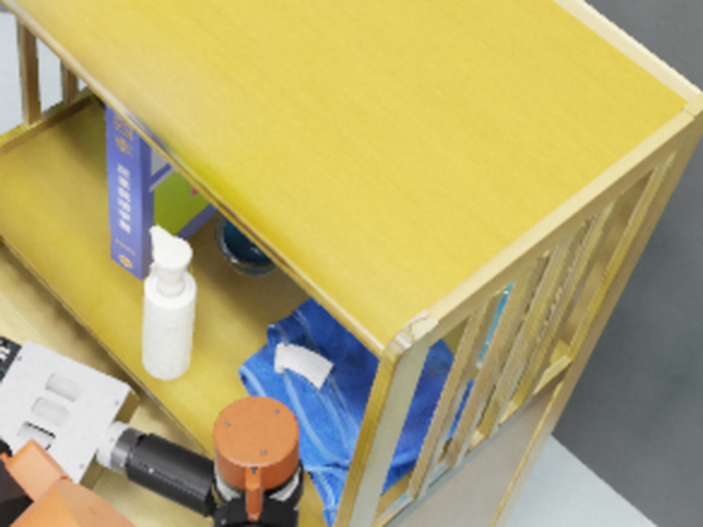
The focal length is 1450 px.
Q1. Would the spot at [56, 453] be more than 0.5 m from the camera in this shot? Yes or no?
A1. yes

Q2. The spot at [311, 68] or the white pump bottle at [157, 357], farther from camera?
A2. Depth comparison of the spot at [311, 68] and the white pump bottle at [157, 357]: the farther is the white pump bottle at [157, 357].

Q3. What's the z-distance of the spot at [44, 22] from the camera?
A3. In camera coordinates, the spot at [44, 22] has a depth of 1.13 m.

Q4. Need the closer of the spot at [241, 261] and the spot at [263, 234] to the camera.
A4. In the comparison between the spot at [241, 261] and the spot at [263, 234], the closer to the camera is the spot at [263, 234].

